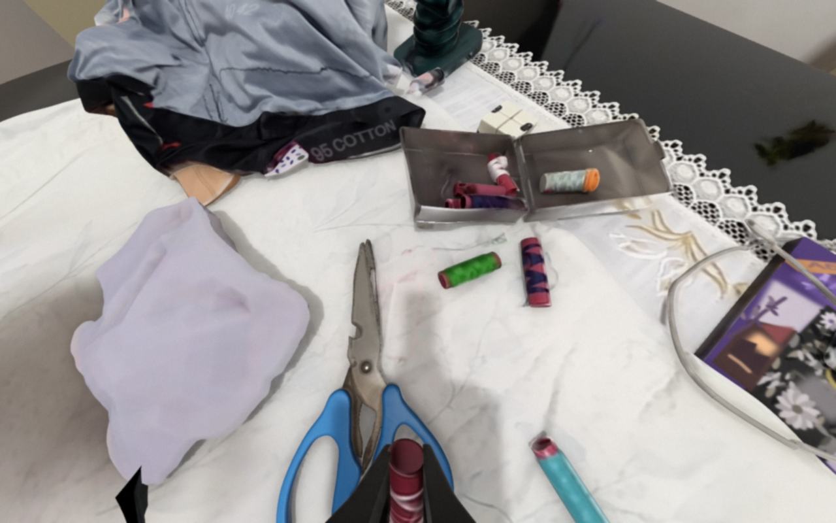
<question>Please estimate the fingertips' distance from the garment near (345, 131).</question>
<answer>0.269 m</answer>
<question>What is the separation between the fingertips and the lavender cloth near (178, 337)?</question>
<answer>0.154 m</answer>
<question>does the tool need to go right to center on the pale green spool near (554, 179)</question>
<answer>yes</answer>
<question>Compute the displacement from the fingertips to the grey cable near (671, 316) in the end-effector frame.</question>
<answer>right by 0.188 m, then up by 0.036 m, then forward by 0.078 m</answer>
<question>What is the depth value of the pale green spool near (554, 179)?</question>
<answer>0.214 m</answer>
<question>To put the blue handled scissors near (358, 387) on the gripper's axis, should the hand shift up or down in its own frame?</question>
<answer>down</answer>
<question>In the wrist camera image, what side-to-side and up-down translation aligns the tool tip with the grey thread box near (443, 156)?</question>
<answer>right by 0.028 m, then up by 0.166 m</answer>
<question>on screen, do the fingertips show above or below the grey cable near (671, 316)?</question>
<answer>below</answer>
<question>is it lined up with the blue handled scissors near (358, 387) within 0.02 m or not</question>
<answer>no</answer>
